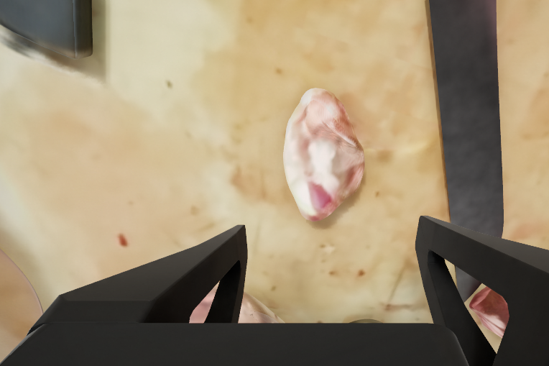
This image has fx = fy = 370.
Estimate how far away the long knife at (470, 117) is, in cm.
17.9
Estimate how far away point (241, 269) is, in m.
0.130
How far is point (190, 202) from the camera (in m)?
0.205
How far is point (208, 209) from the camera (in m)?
0.207
